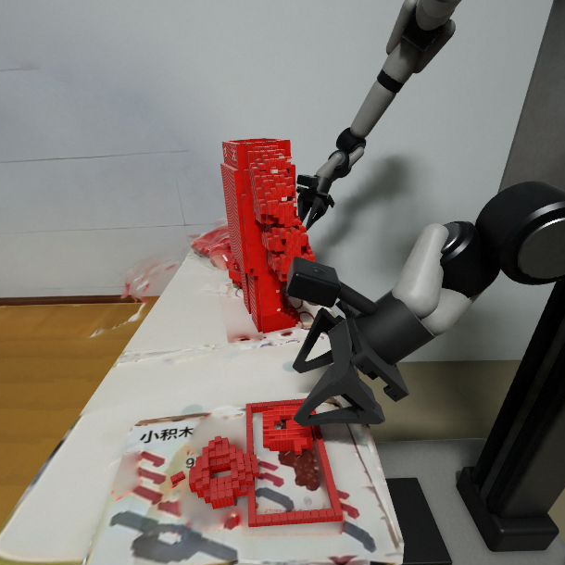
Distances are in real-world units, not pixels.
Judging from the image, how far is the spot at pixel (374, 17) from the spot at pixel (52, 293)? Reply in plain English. I'd say 159.1cm.
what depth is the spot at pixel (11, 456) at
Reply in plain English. Depth: 69.1cm.
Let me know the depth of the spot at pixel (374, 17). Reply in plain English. Around 101.7cm.
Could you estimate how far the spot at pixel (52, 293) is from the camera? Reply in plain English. Estimated at 141.0cm.
